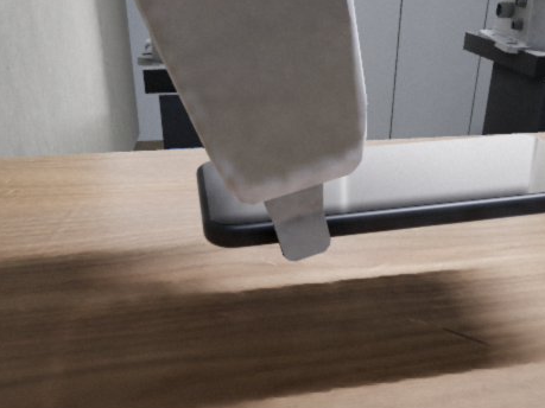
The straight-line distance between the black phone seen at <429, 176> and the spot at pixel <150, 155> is twenty-nine centimetres.
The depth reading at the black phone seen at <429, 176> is twenty-five centimetres.
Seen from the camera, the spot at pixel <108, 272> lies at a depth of thirty-two centimetres.
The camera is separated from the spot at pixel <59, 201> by forty centimetres.
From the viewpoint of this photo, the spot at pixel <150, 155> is forty-eight centimetres away.
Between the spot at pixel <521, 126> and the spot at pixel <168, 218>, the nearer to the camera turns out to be the spot at pixel <168, 218>.
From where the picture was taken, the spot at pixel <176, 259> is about thirty-three centimetres away.
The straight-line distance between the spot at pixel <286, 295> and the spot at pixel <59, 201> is nineteen centimetres.
